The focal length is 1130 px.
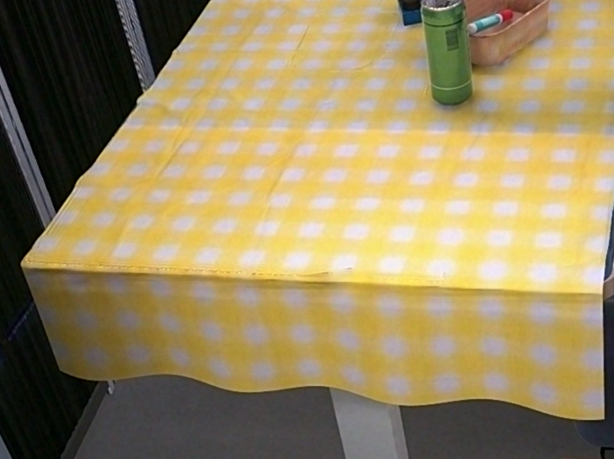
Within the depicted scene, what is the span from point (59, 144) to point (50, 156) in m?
0.041

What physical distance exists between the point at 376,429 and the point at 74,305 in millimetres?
464

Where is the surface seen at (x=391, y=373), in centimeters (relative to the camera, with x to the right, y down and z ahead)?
(9.8, 16.6, 130.8)

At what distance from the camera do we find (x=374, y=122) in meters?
1.500

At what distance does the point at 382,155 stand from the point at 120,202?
34.1cm

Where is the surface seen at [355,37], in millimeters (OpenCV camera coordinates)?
(73, -288, 1695)

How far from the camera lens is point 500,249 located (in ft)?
4.099

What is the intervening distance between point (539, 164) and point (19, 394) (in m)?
1.036

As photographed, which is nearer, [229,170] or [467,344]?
[467,344]

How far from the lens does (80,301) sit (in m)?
1.390

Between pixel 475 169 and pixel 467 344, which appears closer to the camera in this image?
pixel 467 344

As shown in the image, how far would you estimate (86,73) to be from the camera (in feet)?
7.135

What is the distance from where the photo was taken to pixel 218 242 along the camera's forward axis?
4.430 feet

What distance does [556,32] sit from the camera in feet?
5.260

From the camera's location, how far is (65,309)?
1406 mm

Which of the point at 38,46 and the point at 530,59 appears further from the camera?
the point at 38,46

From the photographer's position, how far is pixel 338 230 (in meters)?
1.327
